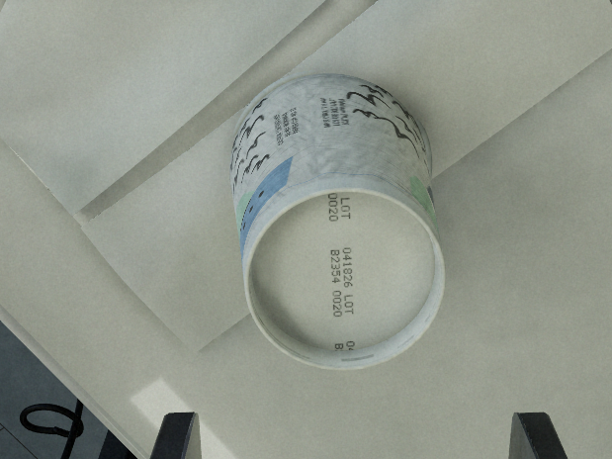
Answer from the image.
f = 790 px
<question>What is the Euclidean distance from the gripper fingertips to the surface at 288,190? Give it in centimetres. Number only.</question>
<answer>8.9</answer>
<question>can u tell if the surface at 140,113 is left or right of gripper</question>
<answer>left</answer>
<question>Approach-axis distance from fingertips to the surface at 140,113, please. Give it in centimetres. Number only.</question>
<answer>18.5</answer>
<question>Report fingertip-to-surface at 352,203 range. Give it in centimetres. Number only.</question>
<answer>8.6</answer>
